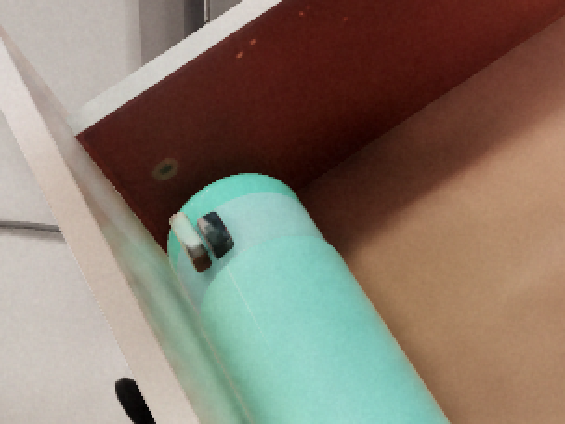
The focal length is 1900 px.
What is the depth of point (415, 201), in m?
0.827
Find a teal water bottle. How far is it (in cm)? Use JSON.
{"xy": [287, 322], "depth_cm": 72.6}
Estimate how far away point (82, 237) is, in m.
0.666
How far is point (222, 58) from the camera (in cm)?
79.3
